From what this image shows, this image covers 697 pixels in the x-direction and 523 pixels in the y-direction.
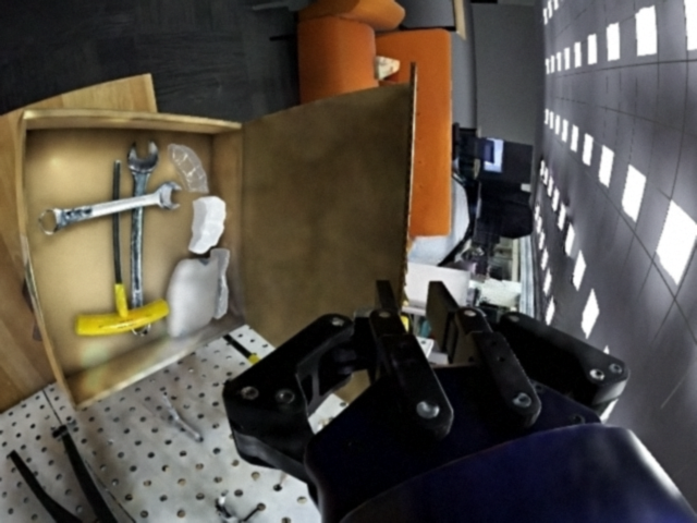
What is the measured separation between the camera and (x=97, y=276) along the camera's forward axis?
244mm

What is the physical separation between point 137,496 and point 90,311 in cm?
18.0

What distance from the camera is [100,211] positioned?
0.226 m

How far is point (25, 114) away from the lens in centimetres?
12.5

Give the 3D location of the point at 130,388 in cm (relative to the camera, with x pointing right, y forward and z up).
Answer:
(-27.9, 32.6, -16.2)

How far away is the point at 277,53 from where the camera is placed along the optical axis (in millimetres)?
1573

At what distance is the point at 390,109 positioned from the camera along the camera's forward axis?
0.177 meters

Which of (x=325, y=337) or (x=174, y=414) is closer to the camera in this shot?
(x=325, y=337)

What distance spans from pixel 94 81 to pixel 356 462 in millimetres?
1315

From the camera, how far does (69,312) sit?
21.8cm

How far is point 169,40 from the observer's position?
974 millimetres

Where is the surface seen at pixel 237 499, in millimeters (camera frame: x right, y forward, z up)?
(-95, 214, -204)

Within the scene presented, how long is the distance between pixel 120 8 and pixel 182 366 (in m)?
1.298

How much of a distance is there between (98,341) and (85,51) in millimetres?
1124

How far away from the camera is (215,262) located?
36.1 centimetres

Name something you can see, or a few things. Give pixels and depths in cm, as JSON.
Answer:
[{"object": "small white chunk", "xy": [203, 232], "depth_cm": 34.0}, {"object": "large silver wrench", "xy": [135, 292], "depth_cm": 28.2}, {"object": "white rounded slab", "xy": [198, 277], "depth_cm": 33.8}, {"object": "small silver wrench", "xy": [70, 214], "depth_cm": 19.7}, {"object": "clear curved packaging", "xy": [196, 173], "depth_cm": 32.3}]

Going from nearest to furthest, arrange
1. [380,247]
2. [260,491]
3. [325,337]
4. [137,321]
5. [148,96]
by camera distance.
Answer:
1. [325,337]
2. [380,247]
3. [260,491]
4. [137,321]
5. [148,96]

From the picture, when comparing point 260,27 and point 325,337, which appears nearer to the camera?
point 325,337
